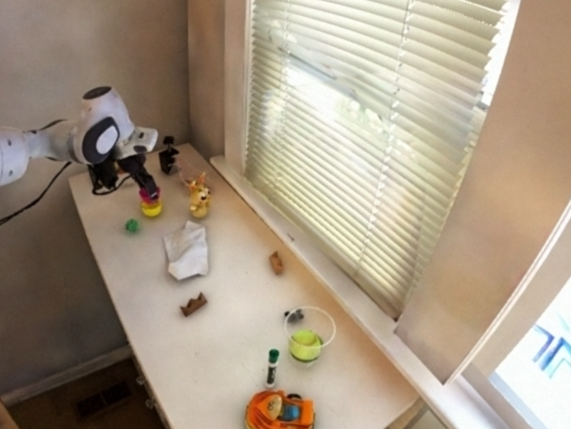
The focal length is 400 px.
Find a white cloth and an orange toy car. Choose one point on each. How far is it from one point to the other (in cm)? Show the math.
White cloth: pixel (190, 246), depth ≈ 97.1 cm
Orange toy car: pixel (279, 416), depth ≈ 67.1 cm
Difference in the image plane ≈ 37.6 cm
Depth difference = 97.1 - 67.1 = 30.0 cm
Total distance = √(difference in the image plane² + depth difference²) = √(37.6² + 30.0²) = 48.1 cm
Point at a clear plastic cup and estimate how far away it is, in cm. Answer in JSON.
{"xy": [314, 321], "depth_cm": 77.7}
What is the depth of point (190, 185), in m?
1.012
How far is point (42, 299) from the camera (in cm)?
144.6
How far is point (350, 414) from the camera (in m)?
0.715
